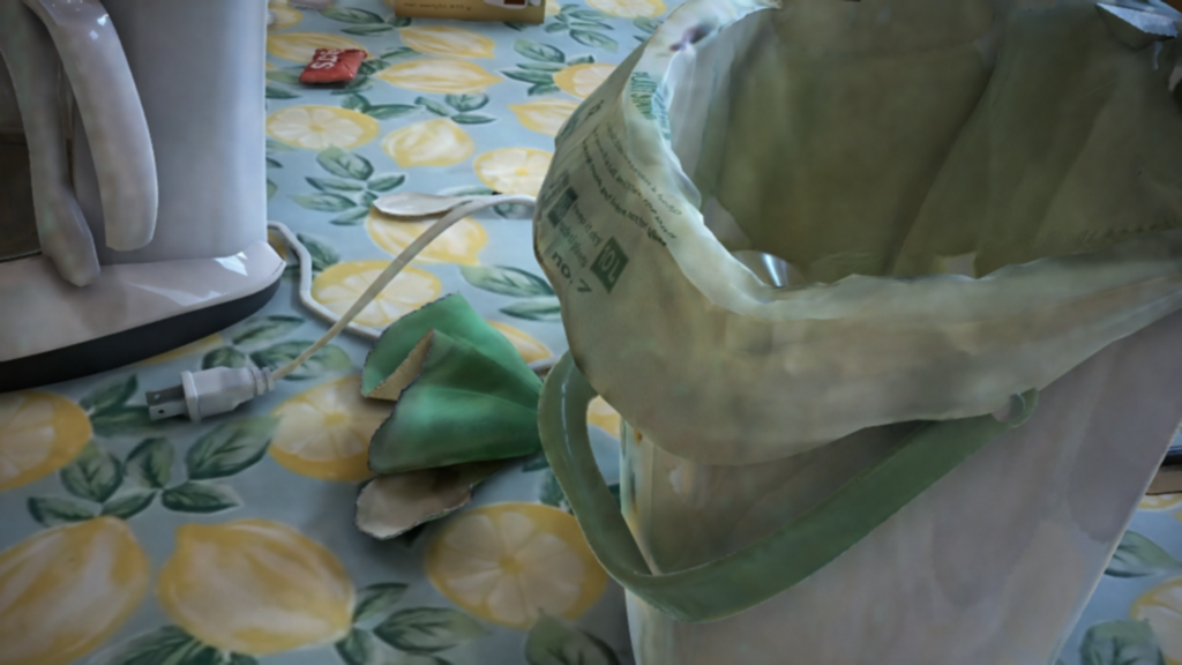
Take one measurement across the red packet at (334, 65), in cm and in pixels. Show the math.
Physical size ≈ 4.1 cm
Opposite edges: (307, 65), (361, 65)
Size in the image = 361 - 307 = 54 px
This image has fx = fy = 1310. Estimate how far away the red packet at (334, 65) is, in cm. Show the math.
Distance from the camera = focal length * physical size / size in the image = 1310 * 4.1 / 54 = 99.5 cm
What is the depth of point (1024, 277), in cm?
32.4
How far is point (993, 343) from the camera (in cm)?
31.4
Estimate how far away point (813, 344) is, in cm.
32.0
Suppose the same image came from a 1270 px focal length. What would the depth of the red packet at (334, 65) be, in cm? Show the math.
Distance from the camera = focal length * physical size / size in the image = 1270 * 4.1 / 54 = 96.4 cm
